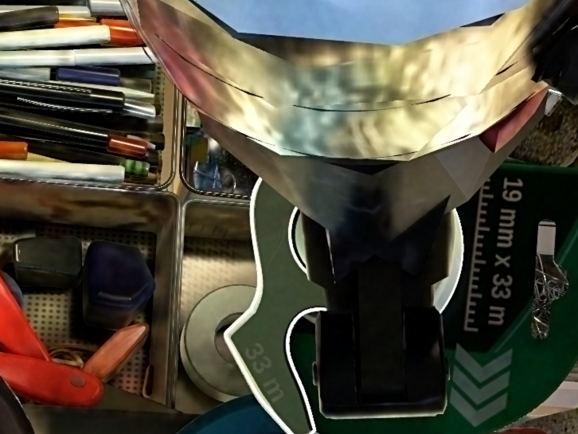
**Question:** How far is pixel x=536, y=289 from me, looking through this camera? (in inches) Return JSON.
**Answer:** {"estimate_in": 29.1}

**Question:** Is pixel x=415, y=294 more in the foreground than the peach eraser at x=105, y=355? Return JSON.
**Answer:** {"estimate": true}

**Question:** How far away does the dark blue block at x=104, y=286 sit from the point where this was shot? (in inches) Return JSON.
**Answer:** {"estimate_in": 27.1}

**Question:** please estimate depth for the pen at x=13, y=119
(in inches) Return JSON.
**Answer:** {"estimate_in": 27.8}

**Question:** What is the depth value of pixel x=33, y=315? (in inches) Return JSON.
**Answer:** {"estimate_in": 28.1}

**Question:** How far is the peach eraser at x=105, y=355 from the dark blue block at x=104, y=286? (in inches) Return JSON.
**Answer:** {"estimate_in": 1.3}

